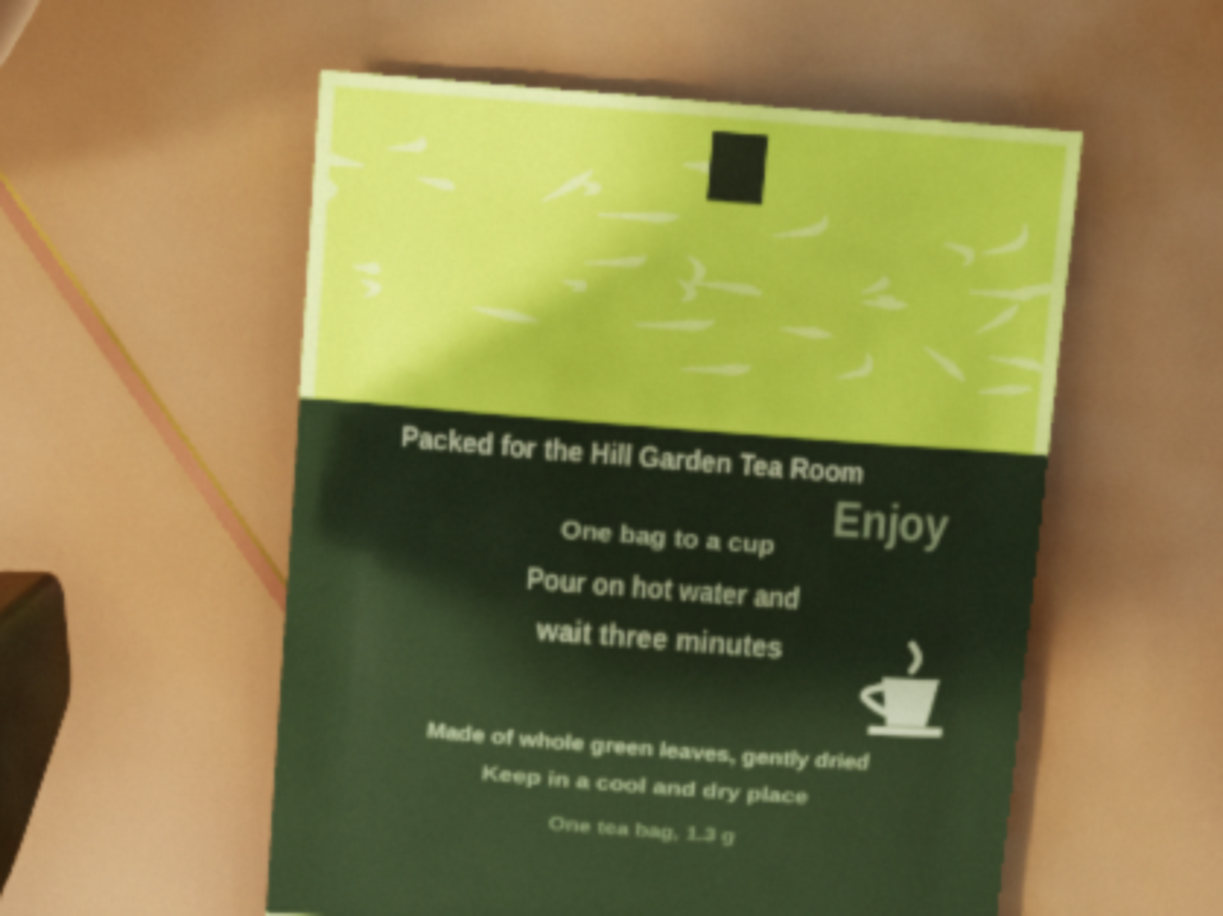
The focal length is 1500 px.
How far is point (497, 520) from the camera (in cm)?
12.7
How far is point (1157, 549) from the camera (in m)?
0.134
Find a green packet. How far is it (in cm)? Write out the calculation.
Position in the image: (593, 465)
Endpoints: (292, 492), (1036, 553)
Span in the image = √((1036 - 292)² + (553 - 492)²) = 746 px
Actual span ≈ 6.4 cm
Depth = focal length · actual span / span in the image = 1500 · 6.4 / 746 = 12.9 cm
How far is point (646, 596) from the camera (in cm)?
12.8
